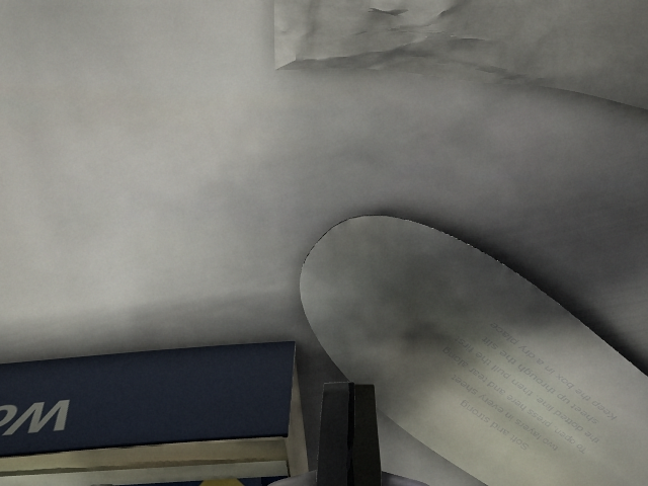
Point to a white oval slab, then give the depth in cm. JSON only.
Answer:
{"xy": [472, 315], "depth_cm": 16.8}

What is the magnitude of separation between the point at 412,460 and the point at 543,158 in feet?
0.34

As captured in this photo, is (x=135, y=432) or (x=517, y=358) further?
(x=517, y=358)

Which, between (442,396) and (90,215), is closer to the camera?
(90,215)

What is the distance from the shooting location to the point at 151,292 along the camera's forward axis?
16.8 centimetres

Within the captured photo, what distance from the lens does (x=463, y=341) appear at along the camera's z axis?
0.17 meters

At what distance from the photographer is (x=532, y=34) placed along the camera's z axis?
13.6cm

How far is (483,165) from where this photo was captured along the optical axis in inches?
6.00

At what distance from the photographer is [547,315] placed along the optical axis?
0.16 m

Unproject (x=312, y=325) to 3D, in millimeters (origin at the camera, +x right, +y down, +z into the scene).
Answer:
(-3, 22, 167)

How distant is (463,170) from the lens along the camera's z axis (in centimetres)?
15.3

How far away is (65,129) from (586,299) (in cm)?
14.3

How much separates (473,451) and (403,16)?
4.99 inches

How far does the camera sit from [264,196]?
6.15 inches

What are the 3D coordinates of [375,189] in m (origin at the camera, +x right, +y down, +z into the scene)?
(0.013, -0.013, 0.155)

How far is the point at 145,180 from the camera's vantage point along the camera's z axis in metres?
0.15

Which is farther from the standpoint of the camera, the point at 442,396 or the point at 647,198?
the point at 442,396
